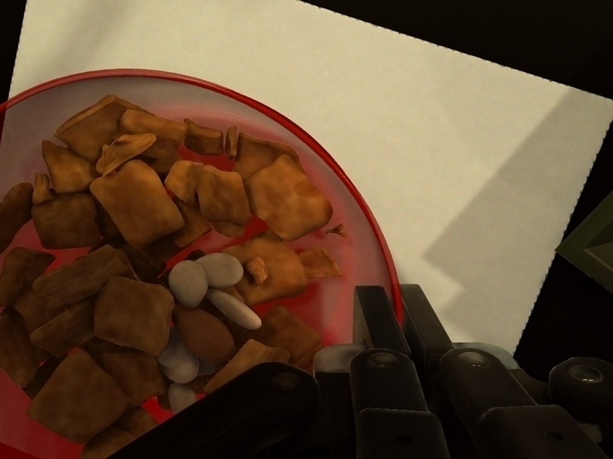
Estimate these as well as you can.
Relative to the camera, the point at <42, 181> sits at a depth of one hundred eighty-one millimetres.
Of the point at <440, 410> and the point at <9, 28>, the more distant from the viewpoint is the point at <9, 28>.
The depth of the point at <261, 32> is one hundred ninety-three millimetres.
